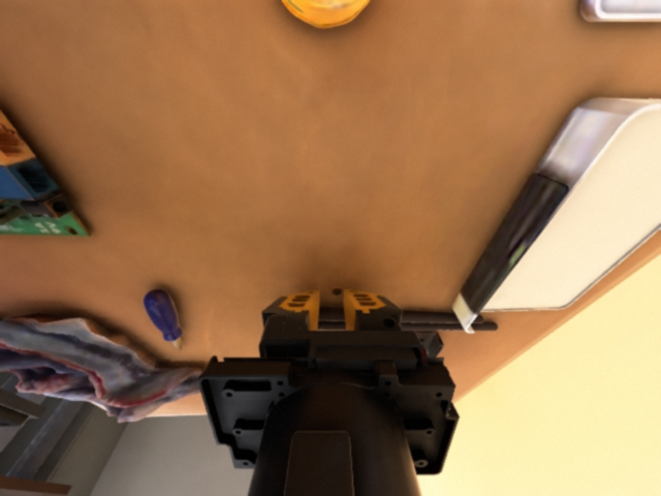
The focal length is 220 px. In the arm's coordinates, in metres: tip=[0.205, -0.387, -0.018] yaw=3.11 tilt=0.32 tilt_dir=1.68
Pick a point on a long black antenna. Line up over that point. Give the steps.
Long black antenna: at (442, 317)
Where the gripper would land: (331, 291)
Error right in the image ~ 0.105 m
Error up in the image ~ -0.035 m
Image right, in the arm's axes = (cos(yaw), sin(yaw)) = (cos(3.11), sin(3.11)) = (-1.000, 0.032)
Image up, in the arm's axes = (-sin(yaw), cos(yaw)) = (-0.032, -1.000)
Move = error right * image right + error up * image up = 0.105 * (-1.000, 0.032) + (-0.035) * (-0.032, -1.000) = (-0.104, 0.038) m
Goal = tip + move = (0.205, -0.387) + (-0.104, 0.038) = (0.101, -0.349) m
Length of the move = sqrt((-0.104)**2 + 0.038**2) = 0.111 m
Lined up to begin with (within 0.02 m)? 0.111 >= 0.02, so no
